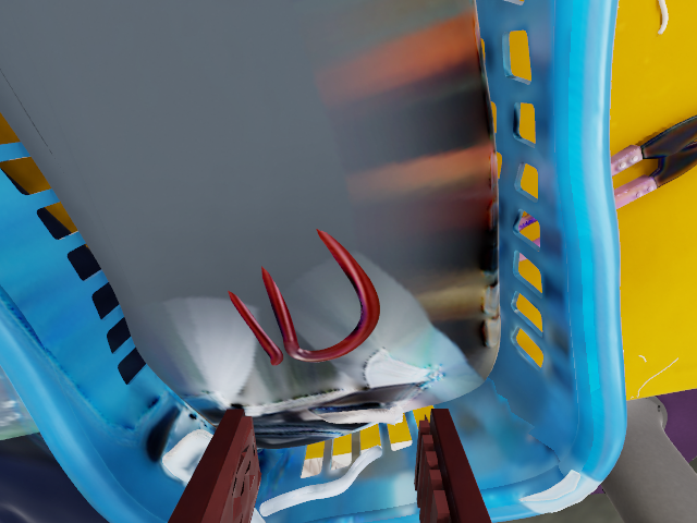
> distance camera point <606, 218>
From where the picture was taken, point <606, 218> is about 97 millimeters away.
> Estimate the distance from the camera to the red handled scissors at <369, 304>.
The camera is separated from the red handled scissors at <369, 304> by 148 millimeters.
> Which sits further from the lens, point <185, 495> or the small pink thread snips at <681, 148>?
In terms of distance to the camera, between the small pink thread snips at <681, 148> and point <185, 495> the larger belongs to the small pink thread snips at <681, 148>.
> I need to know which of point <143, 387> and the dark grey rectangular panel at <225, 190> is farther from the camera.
When point <143, 387> and the dark grey rectangular panel at <225, 190> are compared by camera distance, the farther is point <143, 387>.
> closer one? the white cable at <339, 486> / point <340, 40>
From the camera's viewpoint, the closer of the white cable at <339, 486> and point <340, 40> is point <340, 40>.
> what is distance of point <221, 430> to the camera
Seen from the camera, point <221, 430> lies at a depth of 76 millimeters.
